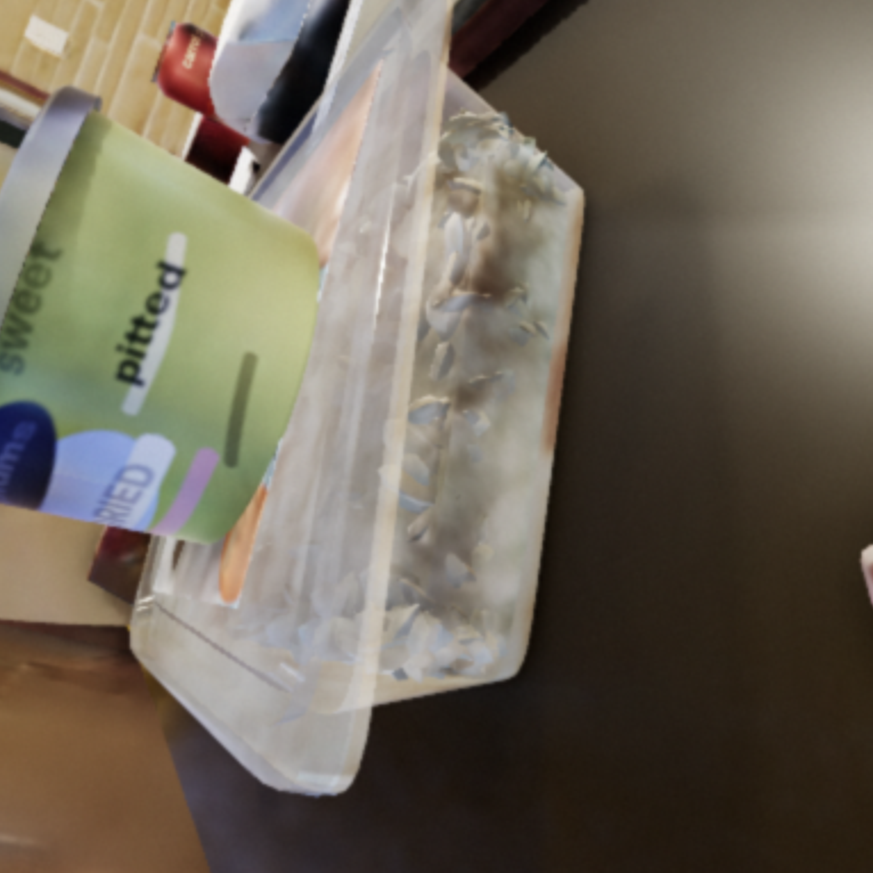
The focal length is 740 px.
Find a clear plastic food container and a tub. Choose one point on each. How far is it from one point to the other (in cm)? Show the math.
Clear plastic food container: pixel (502, 213), depth ≈ 17.4 cm
Tub: pixel (115, 249), depth ≈ 13.5 cm
Offset across the image ≈ 8.0 cm
Depth offset = 17.4 - 13.5 = 3.9 cm
Distance = √(offset across the image² + depth offset²) = √(8.0² + 3.9²) = 8.9 cm
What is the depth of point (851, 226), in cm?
12.2
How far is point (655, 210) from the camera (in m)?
0.17
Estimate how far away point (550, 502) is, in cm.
16.9
